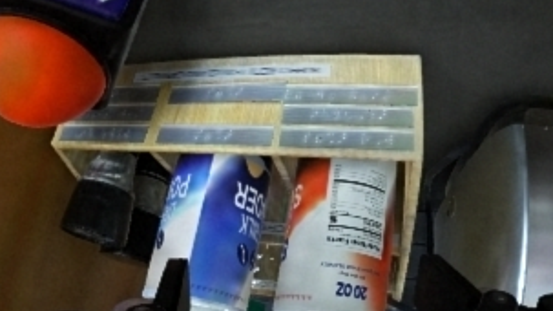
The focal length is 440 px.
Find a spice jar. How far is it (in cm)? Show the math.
Location: (103, 196)
Edges: (73, 189), (133, 201)
Size in pixels = sqrt((133 - 73)^2 + (201 - 189)^2) = 61 px
Real size: about 5.1 cm
Depth = focal length * real size / size in pixels = 440 * 5.1 / 61 = 36.8 cm
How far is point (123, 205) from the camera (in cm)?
34.7
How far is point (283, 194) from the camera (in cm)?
41.8
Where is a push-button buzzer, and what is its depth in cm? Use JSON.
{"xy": [57, 52], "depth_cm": 20.7}
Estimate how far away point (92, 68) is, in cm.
22.6
